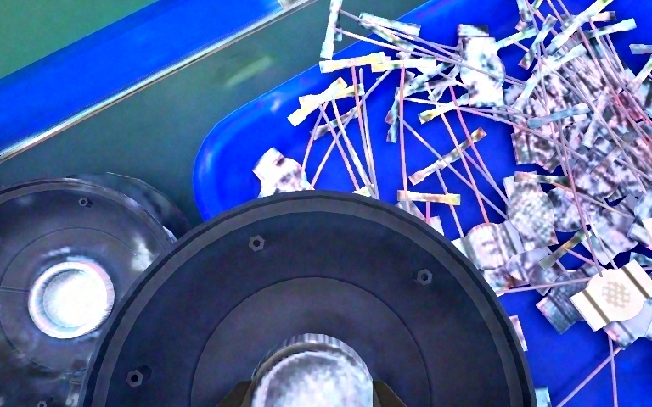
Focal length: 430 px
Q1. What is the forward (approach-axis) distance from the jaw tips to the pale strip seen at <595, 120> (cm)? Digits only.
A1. 13.5

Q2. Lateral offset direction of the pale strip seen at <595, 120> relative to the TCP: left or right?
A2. right

